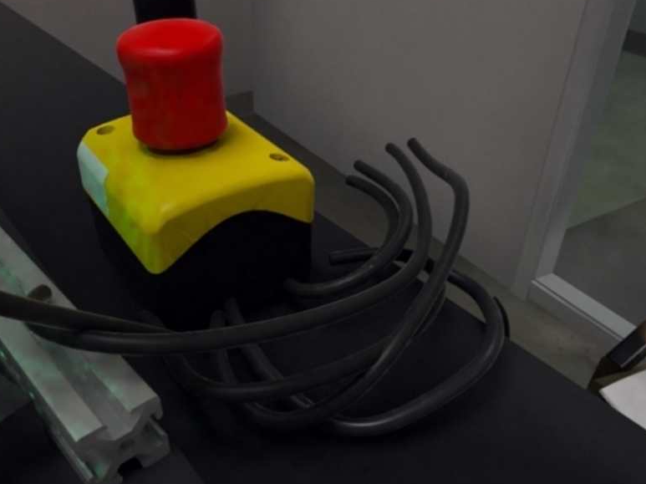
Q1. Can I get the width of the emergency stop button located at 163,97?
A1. 0.034 meters.

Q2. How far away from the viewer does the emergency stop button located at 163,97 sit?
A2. 0.227 meters.

